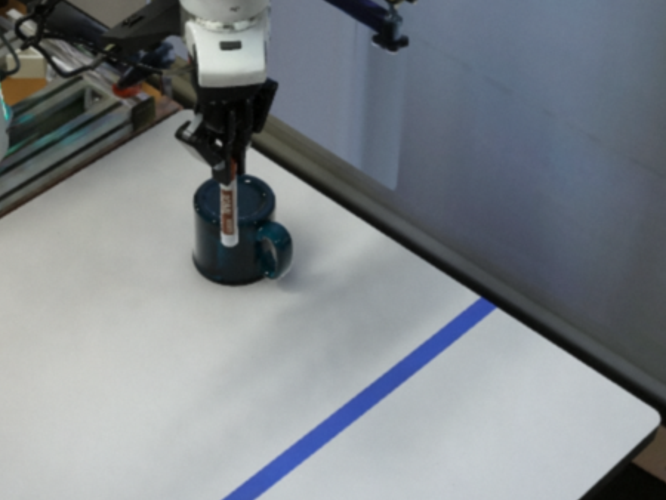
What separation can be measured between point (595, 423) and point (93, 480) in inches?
21.26

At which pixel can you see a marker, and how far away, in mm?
(231,212), 1762 mm

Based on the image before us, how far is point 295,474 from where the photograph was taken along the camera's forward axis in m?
1.72

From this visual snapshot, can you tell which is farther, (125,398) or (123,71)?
(123,71)

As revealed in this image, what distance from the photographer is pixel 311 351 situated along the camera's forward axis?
6.055ft

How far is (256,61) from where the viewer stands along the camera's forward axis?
1.54 meters

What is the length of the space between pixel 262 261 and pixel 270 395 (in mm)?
183

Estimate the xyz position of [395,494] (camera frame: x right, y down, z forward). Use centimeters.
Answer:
(6.5, 25.3, 170.2)

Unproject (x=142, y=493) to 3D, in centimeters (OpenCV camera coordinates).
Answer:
(-19.6, 25.1, 169.3)

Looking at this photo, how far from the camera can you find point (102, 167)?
2.06 meters

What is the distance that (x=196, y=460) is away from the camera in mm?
1726

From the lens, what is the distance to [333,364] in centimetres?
183.2

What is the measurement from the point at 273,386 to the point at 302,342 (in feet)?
0.25

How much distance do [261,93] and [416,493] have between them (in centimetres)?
44.4

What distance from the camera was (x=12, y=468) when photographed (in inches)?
67.37

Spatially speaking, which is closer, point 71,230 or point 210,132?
point 210,132

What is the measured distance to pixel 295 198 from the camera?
6.664ft

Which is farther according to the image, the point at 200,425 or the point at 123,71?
the point at 123,71
